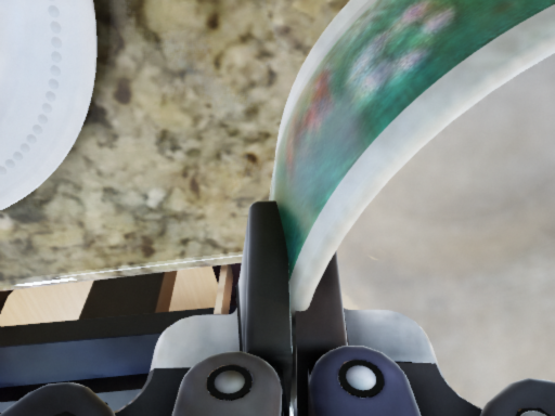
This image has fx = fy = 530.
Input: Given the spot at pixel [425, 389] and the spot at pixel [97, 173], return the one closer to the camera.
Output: spot at pixel [425, 389]
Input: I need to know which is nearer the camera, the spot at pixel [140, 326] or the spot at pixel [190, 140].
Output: spot at pixel [190, 140]
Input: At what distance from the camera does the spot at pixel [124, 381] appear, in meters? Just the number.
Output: 0.36
